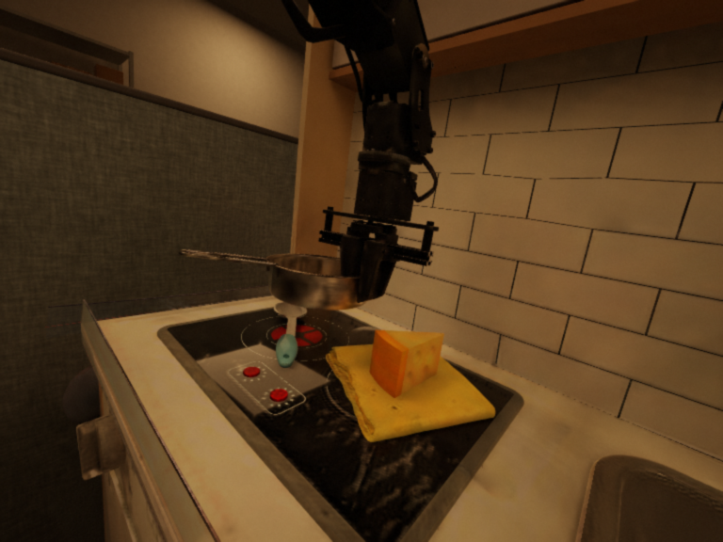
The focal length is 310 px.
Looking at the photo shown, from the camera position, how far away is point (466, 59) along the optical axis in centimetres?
28.8

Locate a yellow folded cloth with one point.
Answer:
[351, 368]

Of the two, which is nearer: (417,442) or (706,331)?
(417,442)

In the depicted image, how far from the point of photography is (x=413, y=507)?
0.480ft

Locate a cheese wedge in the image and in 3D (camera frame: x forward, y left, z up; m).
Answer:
(397, 367), at (0.209, -0.024, -0.065)

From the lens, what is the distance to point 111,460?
22.6 cm

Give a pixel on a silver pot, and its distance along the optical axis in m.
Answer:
[321, 278], 0.228 m

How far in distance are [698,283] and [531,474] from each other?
0.582 ft

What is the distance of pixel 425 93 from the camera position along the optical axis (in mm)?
216

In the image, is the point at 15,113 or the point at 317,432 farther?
the point at 15,113

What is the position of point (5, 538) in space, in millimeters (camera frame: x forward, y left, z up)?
(348, 401, -302)

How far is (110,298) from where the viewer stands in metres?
0.37

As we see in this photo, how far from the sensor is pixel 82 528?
402mm

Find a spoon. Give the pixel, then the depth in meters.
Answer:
(286,354), 0.260 meters

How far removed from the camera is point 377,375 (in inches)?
8.94

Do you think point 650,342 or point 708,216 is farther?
point 650,342

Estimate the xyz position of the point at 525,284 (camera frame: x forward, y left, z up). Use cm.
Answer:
(28.7, -15.3, -1.3)

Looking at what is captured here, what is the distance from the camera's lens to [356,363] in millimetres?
253

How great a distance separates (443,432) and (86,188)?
0.42m

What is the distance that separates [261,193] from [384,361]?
1.187 ft

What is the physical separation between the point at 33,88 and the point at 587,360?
1.820 ft
